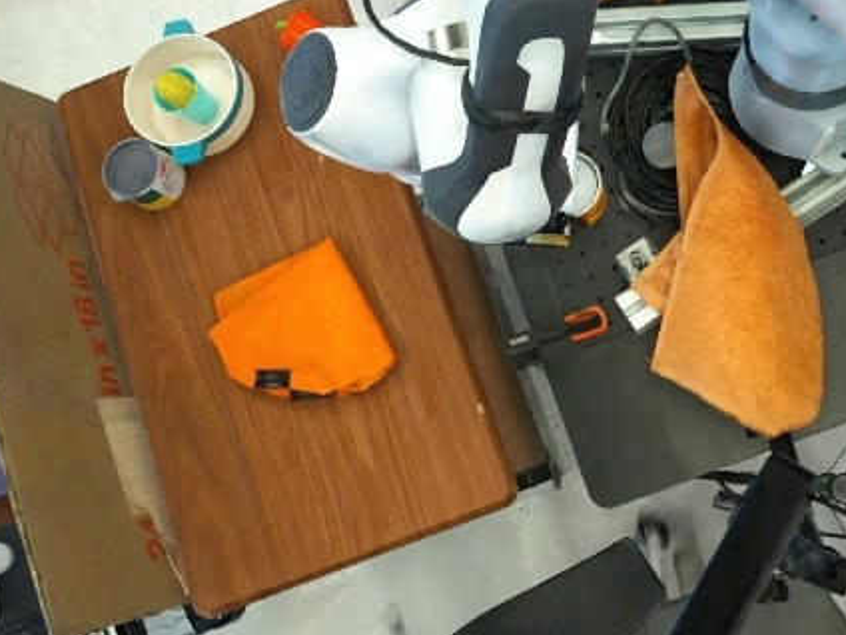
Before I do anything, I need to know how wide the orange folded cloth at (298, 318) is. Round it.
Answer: Somewhere near 16 cm.
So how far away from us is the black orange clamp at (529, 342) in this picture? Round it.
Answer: Approximately 108 cm.
